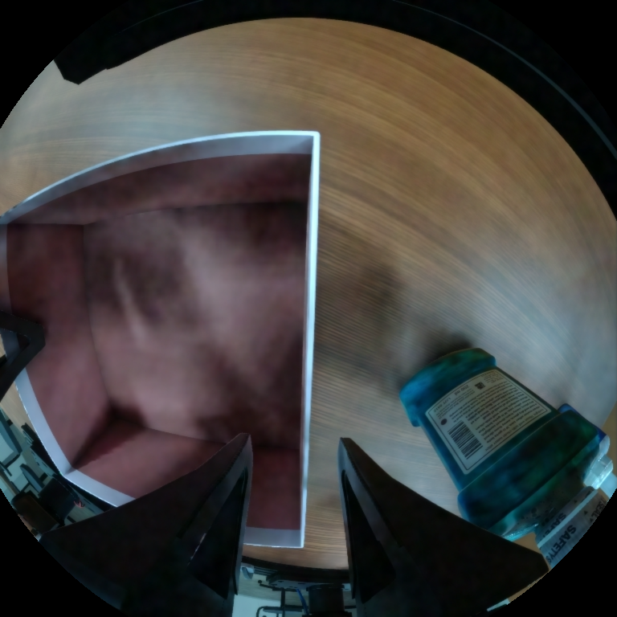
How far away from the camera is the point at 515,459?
62 millimetres

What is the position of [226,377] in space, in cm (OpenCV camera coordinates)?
(-5.9, 4.9, 16.3)

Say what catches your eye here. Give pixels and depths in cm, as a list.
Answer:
- teal mouthwash bottle (480,427): 9.2 cm

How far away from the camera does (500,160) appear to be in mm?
130

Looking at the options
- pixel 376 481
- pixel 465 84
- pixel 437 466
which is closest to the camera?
pixel 376 481

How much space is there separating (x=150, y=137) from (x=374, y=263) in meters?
0.190

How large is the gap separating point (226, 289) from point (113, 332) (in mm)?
111

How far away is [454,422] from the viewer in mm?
108

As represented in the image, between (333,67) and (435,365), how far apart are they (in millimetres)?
229

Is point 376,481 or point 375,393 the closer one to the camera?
point 376,481

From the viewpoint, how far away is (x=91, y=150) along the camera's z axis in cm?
12.3

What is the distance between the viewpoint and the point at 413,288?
0.153 metres

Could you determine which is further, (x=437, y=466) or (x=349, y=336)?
(x=437, y=466)

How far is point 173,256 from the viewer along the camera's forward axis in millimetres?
144

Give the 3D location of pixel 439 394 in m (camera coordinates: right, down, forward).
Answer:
(0.082, 0.054, 0.133)

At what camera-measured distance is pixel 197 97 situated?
12.0 centimetres

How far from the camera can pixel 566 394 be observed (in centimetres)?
18.5

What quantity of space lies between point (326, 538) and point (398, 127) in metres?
0.445
